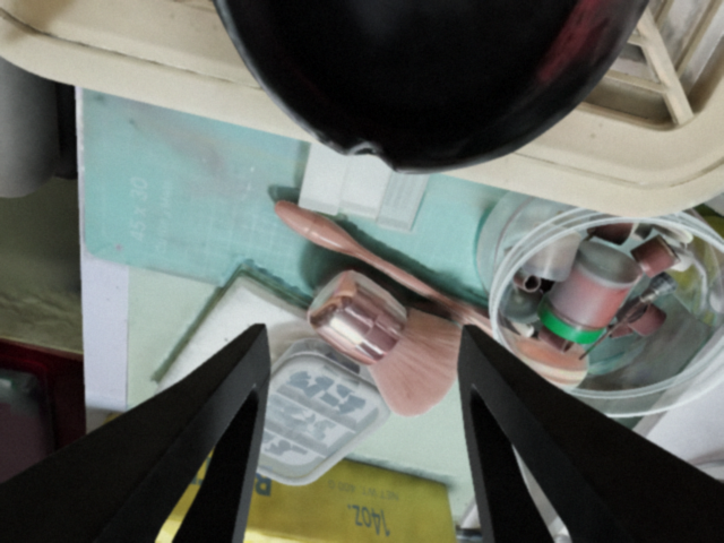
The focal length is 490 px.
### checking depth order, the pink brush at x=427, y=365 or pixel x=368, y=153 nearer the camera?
Pixel x=368, y=153 is in front.

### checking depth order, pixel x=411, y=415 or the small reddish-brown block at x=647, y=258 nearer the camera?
The small reddish-brown block at x=647, y=258 is in front.

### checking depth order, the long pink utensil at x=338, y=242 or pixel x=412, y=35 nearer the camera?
Pixel x=412, y=35 is in front.

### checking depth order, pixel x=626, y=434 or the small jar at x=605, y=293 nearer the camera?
Pixel x=626, y=434 is in front.

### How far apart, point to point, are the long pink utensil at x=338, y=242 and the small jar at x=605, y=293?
roughly 11.6 centimetres

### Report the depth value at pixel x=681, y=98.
13.3 centimetres or so.

